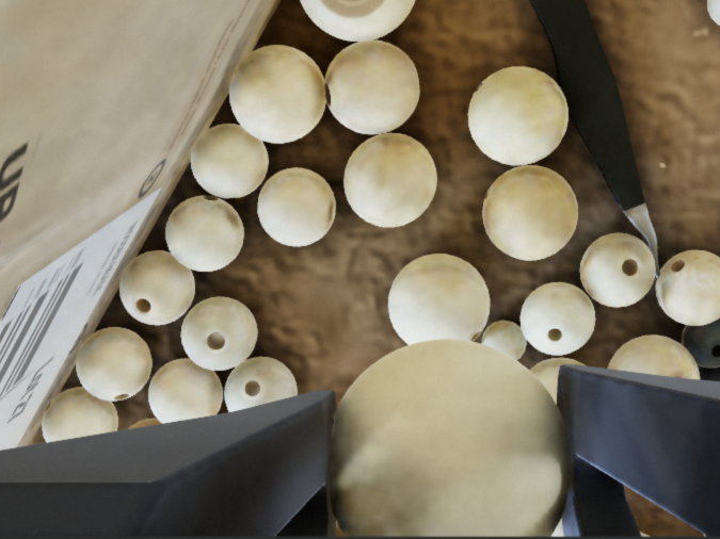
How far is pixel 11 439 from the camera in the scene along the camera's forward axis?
0.253 meters

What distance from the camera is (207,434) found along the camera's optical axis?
0.250ft

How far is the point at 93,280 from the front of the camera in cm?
23.2

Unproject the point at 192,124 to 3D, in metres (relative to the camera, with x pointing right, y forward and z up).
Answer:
(-0.039, 0.236, 0.034)

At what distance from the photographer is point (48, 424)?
0.898 ft

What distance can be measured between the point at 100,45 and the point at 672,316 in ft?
0.558

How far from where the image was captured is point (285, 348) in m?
0.282

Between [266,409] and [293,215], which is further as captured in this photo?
[293,215]

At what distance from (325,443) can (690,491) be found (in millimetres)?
50

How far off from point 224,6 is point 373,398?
11.1 cm

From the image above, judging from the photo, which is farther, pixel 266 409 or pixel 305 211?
pixel 305 211

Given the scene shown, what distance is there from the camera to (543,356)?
10.86 inches

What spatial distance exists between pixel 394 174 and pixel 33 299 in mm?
93

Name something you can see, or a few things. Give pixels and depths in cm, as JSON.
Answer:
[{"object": "medium bead", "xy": [106, 365], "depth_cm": 26.6}, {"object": "black tweezers", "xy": [601, 137], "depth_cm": 24.9}]

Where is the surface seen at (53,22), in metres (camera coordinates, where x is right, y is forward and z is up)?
(-0.036, 0.119, 0.029)

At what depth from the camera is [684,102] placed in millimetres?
254

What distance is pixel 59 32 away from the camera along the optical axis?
0.122 m

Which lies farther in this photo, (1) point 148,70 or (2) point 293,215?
(2) point 293,215
